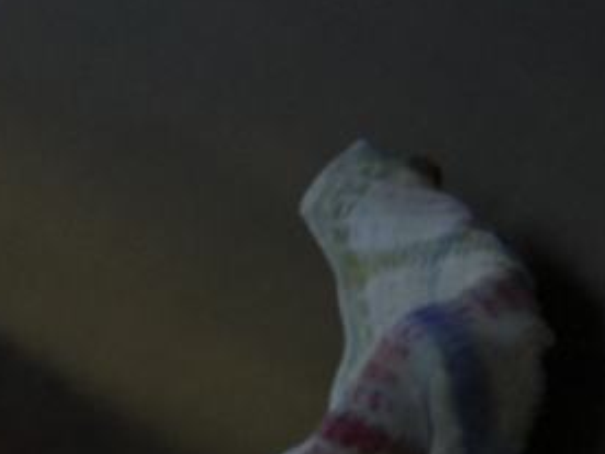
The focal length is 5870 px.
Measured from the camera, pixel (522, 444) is 4 feet away.
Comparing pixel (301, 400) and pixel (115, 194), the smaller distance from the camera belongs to pixel (301, 400).
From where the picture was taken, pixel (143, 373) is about 5 feet away.
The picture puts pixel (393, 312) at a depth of 4 feet.
